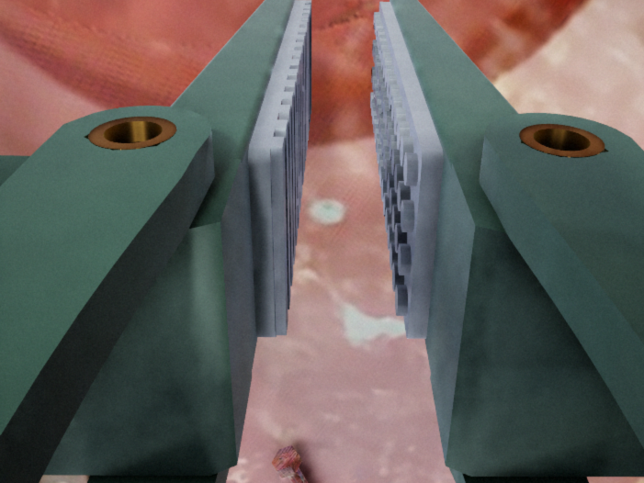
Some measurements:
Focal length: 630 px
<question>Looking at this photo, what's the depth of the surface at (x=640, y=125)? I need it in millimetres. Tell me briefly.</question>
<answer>167 mm.</answer>
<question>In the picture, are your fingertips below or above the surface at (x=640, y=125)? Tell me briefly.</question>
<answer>In the picture, the fingertips are above the surface at (x=640, y=125).</answer>
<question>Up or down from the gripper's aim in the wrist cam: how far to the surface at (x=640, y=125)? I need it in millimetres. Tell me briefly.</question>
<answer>Around 29 mm down, I think.</answer>
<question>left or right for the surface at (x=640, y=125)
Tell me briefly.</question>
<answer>Pretty sure it's right.</answer>
